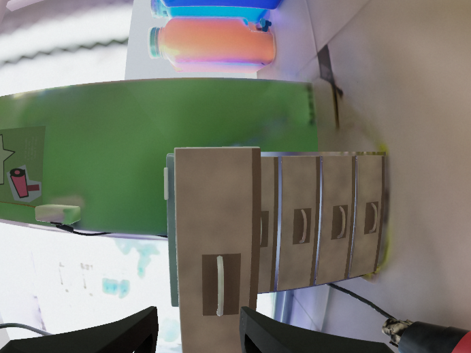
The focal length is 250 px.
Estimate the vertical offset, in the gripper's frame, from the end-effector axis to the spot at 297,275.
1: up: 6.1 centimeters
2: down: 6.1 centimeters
2
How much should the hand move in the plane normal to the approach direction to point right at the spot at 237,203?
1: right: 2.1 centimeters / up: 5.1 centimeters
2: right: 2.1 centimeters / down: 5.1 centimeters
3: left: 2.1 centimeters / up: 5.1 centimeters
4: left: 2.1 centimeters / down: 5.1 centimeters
1
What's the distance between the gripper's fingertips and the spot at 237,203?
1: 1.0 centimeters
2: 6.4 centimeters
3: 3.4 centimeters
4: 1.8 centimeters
2
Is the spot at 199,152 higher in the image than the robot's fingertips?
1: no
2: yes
2
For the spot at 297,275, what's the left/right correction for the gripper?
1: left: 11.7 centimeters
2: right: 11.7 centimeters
2
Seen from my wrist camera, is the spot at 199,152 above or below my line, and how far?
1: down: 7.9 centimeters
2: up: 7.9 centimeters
2
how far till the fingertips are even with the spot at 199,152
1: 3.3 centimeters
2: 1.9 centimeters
1
